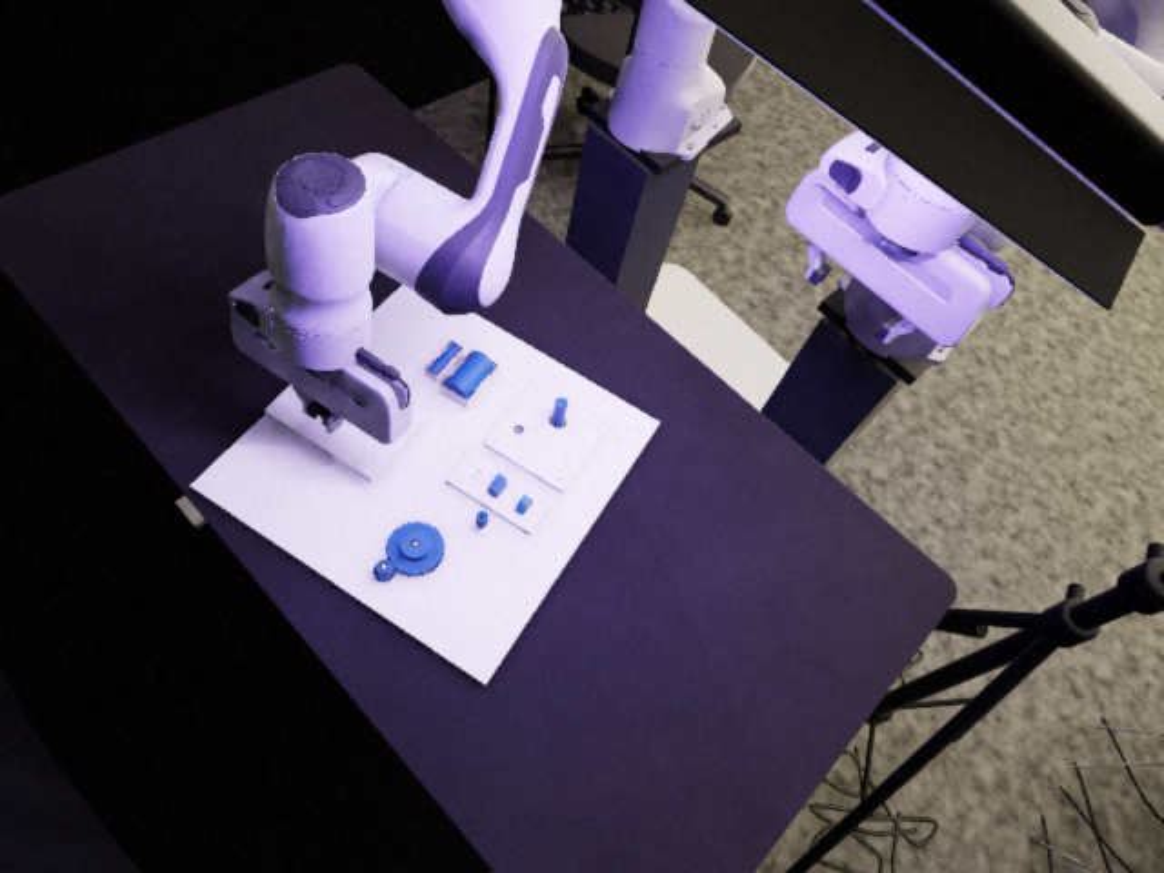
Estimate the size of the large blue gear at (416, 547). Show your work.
Real size ≈ 6.2 cm
Endpoints: (394, 570), (436, 528)
Size in the image = √((436 − 394)² + (570 − 528)²) = 59 px
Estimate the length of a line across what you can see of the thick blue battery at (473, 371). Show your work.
Real size ≈ 6.1 cm
Endpoints: (454, 392), (487, 356)
Size in the image = √((487 − 454)² + (392 − 356)²) = 49 px
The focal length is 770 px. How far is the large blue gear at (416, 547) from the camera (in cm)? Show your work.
Depth = focal length × real size ÷ size in the image = 770 × 6.2 ÷ 59 = 80.9 cm
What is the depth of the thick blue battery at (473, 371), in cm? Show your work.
Depth = focal length × real size ÷ size in the image = 770 × 6.1 ÷ 49 = 95.9 cm
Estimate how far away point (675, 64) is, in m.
1.107
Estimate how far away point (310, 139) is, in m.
1.136
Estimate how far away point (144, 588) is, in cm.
147.8
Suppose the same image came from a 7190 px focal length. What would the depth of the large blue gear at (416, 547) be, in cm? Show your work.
Depth = focal length × real size ÷ size in the image = 7190 × 6.2 ÷ 59 = 755.6 cm
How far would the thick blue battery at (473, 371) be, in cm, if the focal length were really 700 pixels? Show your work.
Depth = focal length × real size ÷ size in the image = 700 × 6.1 ÷ 49 = 87.1 cm
